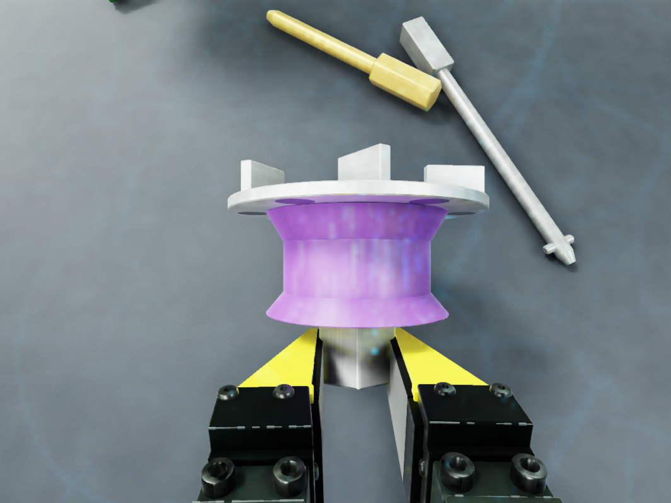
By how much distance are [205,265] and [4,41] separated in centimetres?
18.0

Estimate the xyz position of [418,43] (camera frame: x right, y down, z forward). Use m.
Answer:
(0.042, -0.105, 0.196)

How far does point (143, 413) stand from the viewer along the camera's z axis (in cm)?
14.9

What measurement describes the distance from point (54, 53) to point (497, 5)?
24.7cm

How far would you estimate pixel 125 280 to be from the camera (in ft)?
0.550

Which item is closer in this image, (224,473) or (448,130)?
(224,473)

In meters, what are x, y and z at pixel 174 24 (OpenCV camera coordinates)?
(-0.090, -0.127, 0.218)

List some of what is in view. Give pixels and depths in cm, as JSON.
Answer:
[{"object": "pulley", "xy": [361, 248], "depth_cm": 9.2}, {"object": "bolt", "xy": [427, 92], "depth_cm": 18.3}, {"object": "grey rod", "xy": [422, 48], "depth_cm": 19.5}]

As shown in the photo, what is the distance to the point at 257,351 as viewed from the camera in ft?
0.516

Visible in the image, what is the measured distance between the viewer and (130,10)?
0.729 ft

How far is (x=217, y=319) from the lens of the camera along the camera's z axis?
16.2cm

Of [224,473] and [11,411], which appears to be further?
[11,411]

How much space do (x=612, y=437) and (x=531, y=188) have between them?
4.21 inches

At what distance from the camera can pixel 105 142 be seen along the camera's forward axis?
192 millimetres

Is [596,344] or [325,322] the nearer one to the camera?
[325,322]

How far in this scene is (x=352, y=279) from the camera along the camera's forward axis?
0.302 ft

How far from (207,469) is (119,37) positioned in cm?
23.7

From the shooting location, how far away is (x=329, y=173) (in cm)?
18.5
